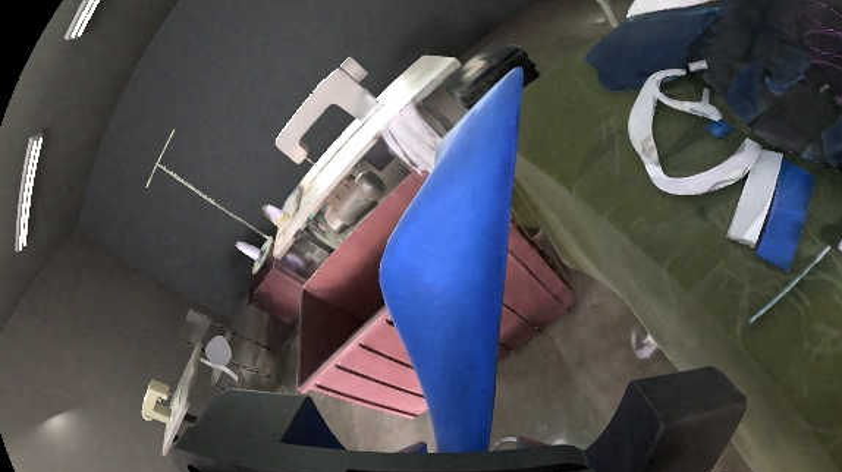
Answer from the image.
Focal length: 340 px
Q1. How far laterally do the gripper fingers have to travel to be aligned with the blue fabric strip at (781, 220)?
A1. For the blue fabric strip at (781, 220): 28.2 centimeters to the right.

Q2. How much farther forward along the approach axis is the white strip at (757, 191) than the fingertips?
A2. About 13.3 centimeters, forward only.

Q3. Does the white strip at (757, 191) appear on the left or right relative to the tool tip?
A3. The white strip at (757, 191)? right.

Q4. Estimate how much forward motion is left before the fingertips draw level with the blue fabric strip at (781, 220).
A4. Close to 10.1 centimeters.

